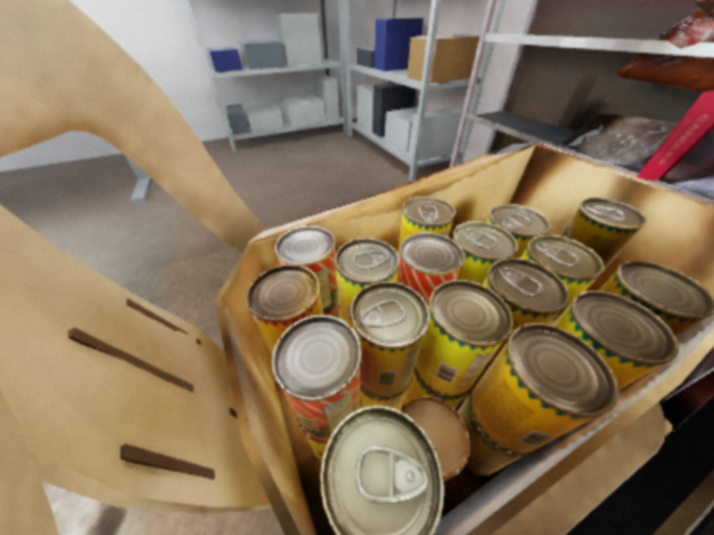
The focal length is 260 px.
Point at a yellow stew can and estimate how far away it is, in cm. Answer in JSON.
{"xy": [467, 347], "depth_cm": 16.4}
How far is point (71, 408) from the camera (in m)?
0.077
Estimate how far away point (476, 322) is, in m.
0.175
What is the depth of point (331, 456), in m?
0.123
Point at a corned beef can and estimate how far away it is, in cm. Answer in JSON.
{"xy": [326, 365], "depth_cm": 15.5}
